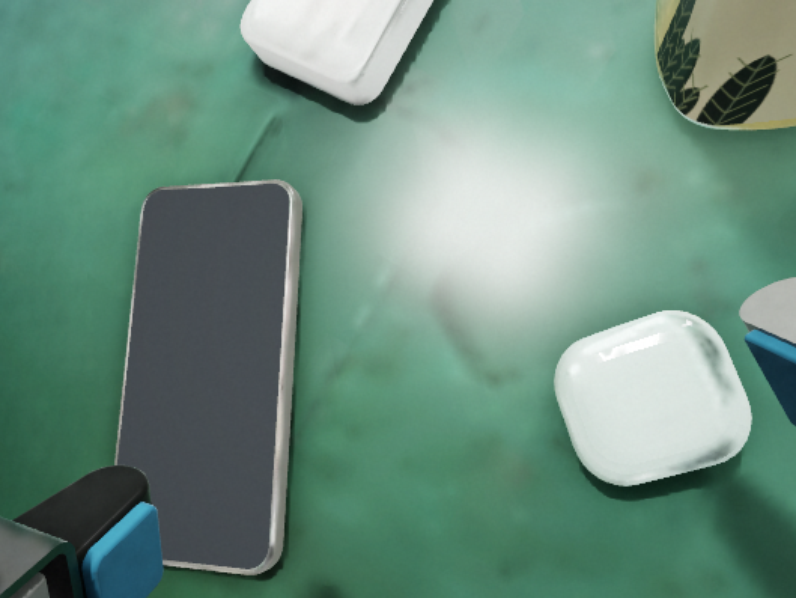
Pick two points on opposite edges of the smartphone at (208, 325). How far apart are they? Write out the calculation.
Physical size ≈ 15.6 cm
Edges: (195, 569), (217, 184)
Apparent size = √((217 − 195)² + (569 − 184)²) = 386 px
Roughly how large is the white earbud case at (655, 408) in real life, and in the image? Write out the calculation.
Physical size ≈ 4.8 cm
Edges: (626, 322), (677, 474)
Apparent size = √((677 − 626)² + (474 − 322)²) = 160 px
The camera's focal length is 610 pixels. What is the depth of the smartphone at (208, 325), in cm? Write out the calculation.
Depth = focal length × physical size / apparent size = 610 × 15.6 / 386 = 24.7 cm
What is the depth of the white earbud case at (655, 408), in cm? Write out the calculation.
Depth = focal length × physical size / apparent size = 610 × 4.8 / 160 = 18.3 cm
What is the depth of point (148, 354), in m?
0.255
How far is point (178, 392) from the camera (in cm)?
24.8
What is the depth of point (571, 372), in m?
0.197
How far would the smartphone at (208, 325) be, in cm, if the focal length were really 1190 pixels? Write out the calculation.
Depth = focal length × physical size / apparent size = 1190 × 15.6 / 386 = 48.1 cm
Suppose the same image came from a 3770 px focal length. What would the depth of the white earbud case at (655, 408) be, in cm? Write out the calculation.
Depth = focal length × physical size / apparent size = 3770 × 4.8 / 160 = 113.1 cm
